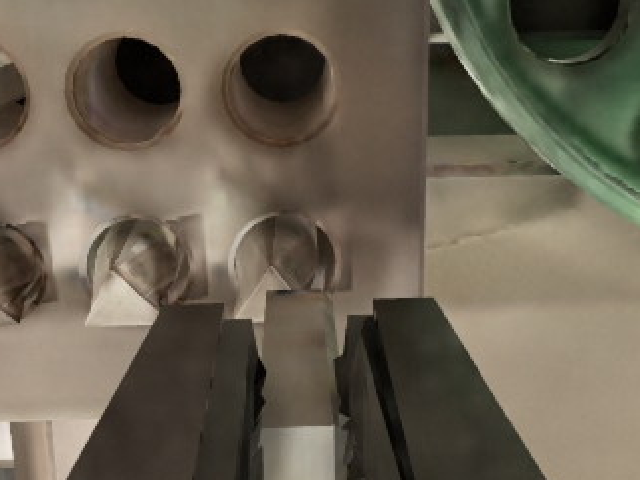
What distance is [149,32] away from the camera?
103mm

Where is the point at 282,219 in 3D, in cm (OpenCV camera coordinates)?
(-0.4, -0.2, 11.2)

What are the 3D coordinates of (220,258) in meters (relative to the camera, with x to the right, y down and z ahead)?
(-0.011, 0.002, 0.111)

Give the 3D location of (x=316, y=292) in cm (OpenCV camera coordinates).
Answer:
(0.0, 0.5, 8.7)

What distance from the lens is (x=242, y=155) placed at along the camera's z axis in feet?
0.352

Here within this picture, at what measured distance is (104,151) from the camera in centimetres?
10.7

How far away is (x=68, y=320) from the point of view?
4.42 inches

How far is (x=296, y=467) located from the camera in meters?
0.063

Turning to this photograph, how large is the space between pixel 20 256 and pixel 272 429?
0.191 ft

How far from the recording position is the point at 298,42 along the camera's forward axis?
13.2cm

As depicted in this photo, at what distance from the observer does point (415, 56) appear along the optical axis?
0.344 ft

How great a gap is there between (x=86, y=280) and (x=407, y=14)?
0.047 m

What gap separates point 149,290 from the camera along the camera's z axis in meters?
0.104

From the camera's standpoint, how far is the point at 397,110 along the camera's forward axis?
107 millimetres
